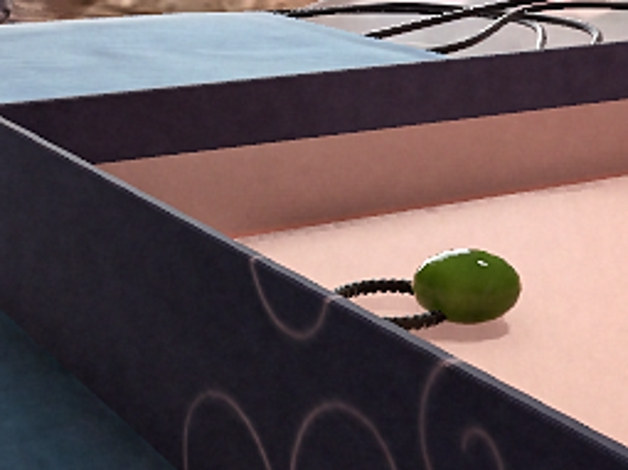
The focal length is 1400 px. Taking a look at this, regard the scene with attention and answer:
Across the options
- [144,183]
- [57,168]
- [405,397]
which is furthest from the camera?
[144,183]

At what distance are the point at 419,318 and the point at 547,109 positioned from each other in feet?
0.300

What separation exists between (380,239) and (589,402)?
0.247 feet

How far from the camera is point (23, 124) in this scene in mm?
221

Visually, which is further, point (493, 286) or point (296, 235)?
point (296, 235)

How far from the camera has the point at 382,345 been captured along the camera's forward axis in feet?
0.396

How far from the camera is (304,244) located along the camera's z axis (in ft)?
0.797

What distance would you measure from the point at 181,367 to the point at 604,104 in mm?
151

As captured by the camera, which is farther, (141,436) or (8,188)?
(8,188)

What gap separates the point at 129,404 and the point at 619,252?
0.333ft

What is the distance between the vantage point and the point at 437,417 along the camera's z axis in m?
0.115

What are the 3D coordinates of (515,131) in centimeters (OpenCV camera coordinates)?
(3.9, -2.0, 27.3)

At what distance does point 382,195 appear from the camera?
0.261m

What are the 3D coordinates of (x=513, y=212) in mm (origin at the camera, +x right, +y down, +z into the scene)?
(37, -4, 263)

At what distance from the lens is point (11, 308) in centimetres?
21.0

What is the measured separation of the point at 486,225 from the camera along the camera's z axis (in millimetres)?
255

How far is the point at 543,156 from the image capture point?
0.278m

